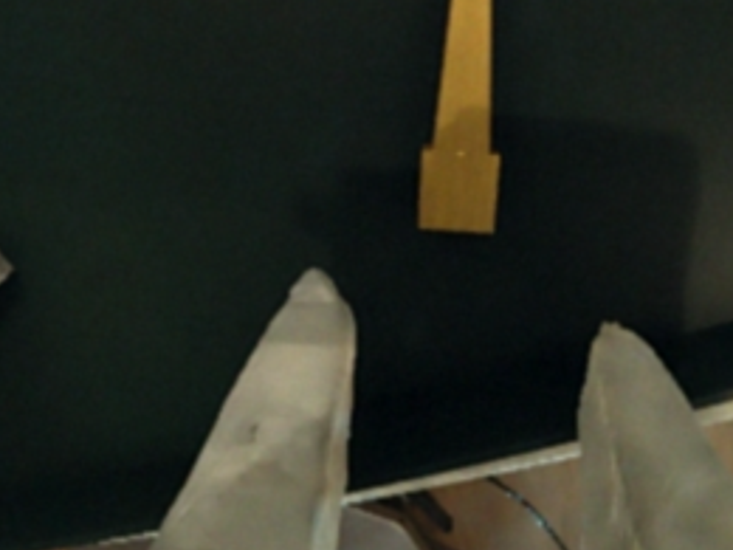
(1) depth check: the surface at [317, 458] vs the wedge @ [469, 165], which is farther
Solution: wedge @ [469, 165]
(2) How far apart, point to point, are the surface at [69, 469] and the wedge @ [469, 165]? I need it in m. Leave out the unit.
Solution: 0.112
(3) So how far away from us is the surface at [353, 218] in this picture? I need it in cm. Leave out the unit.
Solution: 15.4
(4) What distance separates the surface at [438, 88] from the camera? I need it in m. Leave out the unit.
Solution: 0.144
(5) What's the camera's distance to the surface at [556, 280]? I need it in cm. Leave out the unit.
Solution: 15.6
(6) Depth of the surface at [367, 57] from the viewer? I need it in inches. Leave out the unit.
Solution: 5.6
